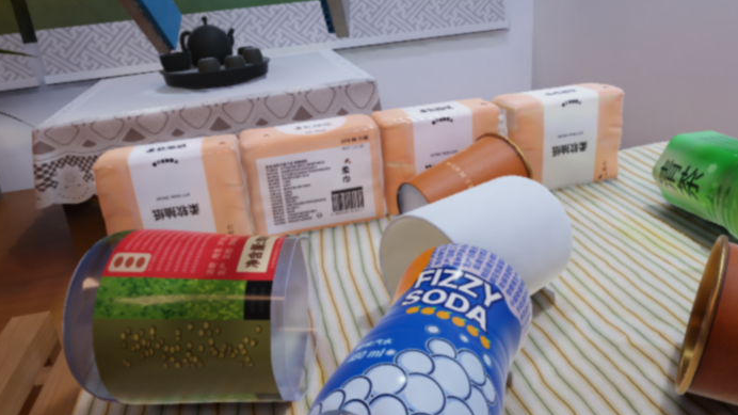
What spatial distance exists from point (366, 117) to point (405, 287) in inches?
9.44

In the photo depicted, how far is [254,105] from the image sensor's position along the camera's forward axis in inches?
43.59

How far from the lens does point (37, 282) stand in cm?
110.8

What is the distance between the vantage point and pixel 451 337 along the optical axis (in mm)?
209

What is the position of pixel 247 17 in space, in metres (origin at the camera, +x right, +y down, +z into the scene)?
(-0.378, -0.592, 1.697)

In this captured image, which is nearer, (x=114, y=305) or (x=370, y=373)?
(x=370, y=373)

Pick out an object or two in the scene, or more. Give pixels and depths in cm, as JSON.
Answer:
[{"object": "clear bottle", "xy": [144, 308], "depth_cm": 23.8}, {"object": "orange tissue pack", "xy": [278, 178], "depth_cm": 44.6}]

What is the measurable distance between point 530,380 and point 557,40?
1.73 m

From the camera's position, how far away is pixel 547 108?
0.48 metres

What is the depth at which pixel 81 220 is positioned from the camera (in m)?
1.12

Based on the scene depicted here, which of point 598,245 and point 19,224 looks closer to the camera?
point 598,245

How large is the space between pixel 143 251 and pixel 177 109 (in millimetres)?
895

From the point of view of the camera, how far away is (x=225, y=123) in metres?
1.11

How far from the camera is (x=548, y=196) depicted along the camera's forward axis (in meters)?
0.33

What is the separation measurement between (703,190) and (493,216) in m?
0.20

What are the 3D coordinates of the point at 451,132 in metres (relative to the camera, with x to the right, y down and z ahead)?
(0.070, -0.064, 0.471)

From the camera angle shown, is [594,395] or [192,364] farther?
[594,395]

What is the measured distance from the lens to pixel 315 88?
44.40 inches
